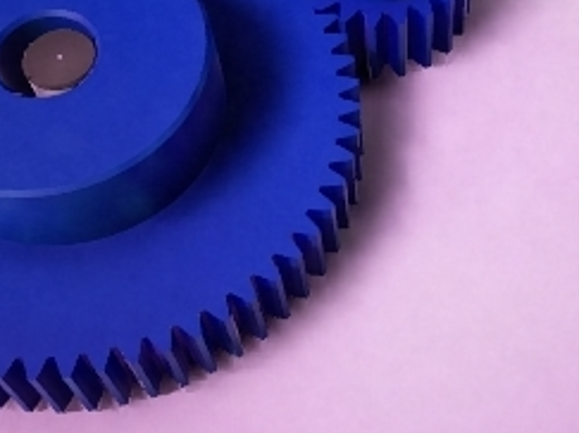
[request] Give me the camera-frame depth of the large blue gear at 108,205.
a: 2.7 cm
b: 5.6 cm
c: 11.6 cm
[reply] c
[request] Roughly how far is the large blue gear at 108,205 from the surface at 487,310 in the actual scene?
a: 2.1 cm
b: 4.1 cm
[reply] b
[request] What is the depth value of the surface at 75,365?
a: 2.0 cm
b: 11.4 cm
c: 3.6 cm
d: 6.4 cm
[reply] b
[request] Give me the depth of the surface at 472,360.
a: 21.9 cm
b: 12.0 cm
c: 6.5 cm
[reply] b
